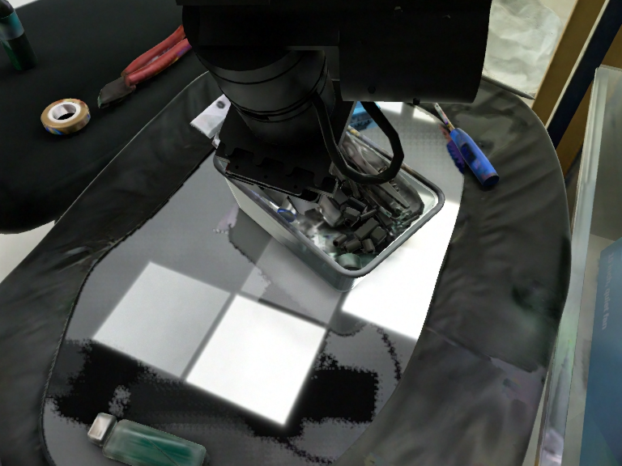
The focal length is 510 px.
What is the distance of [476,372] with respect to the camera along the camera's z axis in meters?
0.358

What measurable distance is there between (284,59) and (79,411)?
0.273m

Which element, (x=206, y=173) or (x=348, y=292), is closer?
(x=348, y=292)

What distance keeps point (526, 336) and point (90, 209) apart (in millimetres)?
372

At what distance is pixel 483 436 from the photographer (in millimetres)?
332

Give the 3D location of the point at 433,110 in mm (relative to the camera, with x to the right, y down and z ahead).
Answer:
(128, -128, 533)

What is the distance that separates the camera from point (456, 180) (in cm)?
47.6

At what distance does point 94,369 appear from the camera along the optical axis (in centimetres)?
36.0

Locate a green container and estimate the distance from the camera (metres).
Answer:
(146, 452), 0.318 metres

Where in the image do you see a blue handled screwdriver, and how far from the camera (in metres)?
(475, 158), 0.472 metres

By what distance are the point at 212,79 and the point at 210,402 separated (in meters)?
0.359

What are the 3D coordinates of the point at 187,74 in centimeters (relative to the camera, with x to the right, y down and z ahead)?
(-15.2, -19.5, 62.7)

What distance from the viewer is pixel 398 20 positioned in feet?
0.659

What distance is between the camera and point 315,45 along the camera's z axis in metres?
0.204

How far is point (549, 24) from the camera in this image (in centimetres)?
122.1

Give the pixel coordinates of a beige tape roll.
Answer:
[67,124]

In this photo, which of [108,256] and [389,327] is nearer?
[389,327]

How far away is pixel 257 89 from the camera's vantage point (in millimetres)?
228

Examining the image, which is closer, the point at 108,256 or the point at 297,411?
the point at 297,411

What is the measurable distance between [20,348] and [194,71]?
393 millimetres
